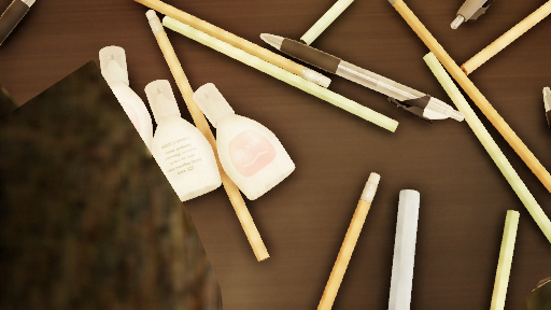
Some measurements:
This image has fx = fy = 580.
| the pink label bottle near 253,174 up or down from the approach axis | down |
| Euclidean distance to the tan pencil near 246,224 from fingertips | 286 millimeters |
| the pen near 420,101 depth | 371 millimeters |
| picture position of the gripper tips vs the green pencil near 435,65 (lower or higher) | lower |
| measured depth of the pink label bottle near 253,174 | 350 millimeters |
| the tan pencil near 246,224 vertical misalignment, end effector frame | down: 125 millimeters |
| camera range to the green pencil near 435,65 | 382 millimeters |
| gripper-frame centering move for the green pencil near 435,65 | right: 95 millimeters, down: 38 millimeters |
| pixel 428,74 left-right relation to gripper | right |
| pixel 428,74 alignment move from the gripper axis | right: 92 millimeters, down: 46 millimeters |
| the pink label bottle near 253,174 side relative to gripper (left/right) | left |
